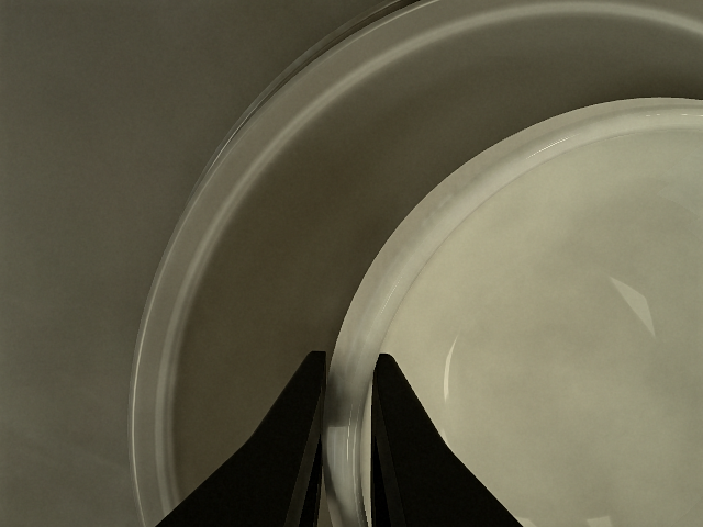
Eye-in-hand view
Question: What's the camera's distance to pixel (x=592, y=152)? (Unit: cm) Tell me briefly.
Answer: By my estimate, pixel (x=592, y=152) is 11.5 cm from the camera.

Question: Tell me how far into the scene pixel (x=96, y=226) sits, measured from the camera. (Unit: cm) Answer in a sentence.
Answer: Seen from the camera, pixel (x=96, y=226) lies at a depth of 16.0 cm.

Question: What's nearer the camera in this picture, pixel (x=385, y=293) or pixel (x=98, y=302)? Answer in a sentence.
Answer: Checking pixel (x=385, y=293) against pixel (x=98, y=302), the one with less depth is pixel (x=385, y=293).

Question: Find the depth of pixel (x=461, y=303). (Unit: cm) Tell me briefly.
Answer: The depth at pixel (x=461, y=303) is 14.0 cm.

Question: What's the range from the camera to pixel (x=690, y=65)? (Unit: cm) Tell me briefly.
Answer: The distance between the lens and pixel (x=690, y=65) is 12.1 cm.

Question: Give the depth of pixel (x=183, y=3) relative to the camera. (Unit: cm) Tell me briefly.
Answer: The camera's distance to pixel (x=183, y=3) comes out to 15.1 cm.

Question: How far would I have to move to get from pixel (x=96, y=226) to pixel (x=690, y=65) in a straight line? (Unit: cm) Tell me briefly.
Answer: The distance from pixel (x=96, y=226) to pixel (x=690, y=65) is 15.0 cm.

